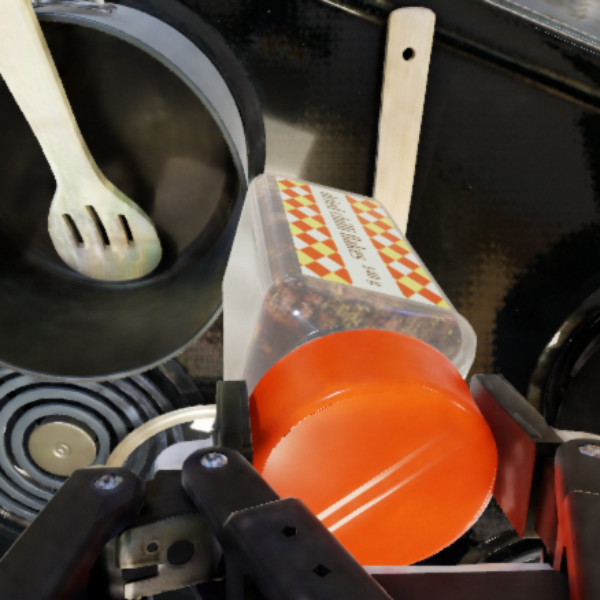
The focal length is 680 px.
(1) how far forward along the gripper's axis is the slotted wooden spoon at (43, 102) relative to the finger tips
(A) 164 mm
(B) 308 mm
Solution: (A) 164 mm
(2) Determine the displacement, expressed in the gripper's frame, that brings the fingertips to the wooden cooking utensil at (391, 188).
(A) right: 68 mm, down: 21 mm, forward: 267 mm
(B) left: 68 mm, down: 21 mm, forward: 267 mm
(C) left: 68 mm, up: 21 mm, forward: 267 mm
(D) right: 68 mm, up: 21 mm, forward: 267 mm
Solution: (D) right: 68 mm, up: 21 mm, forward: 267 mm
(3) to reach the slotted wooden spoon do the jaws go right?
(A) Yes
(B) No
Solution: (B) No
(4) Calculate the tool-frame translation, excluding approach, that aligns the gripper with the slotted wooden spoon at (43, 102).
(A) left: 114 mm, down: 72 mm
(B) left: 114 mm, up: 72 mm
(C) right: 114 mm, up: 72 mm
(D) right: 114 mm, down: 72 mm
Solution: (B) left: 114 mm, up: 72 mm
